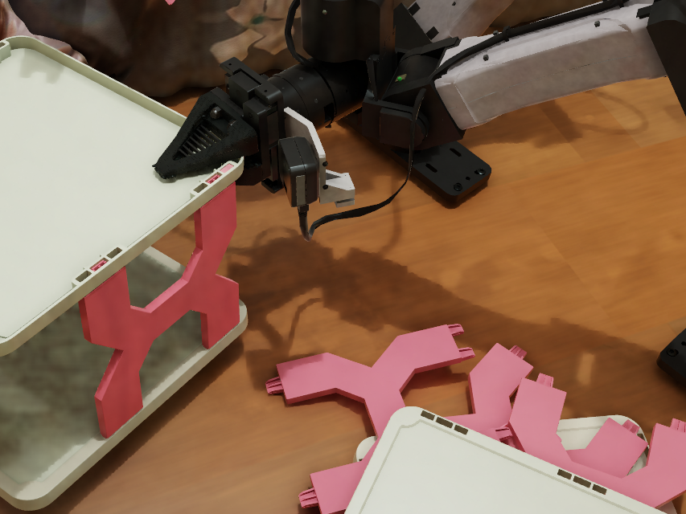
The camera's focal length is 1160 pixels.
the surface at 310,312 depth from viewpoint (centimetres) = 111
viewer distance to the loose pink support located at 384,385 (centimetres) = 103
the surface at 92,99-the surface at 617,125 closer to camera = surface at 92,99
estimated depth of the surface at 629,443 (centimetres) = 103
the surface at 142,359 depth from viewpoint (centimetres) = 92
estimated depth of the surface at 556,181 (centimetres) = 128
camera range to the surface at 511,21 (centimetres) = 144
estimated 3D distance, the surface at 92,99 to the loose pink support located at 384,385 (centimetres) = 35
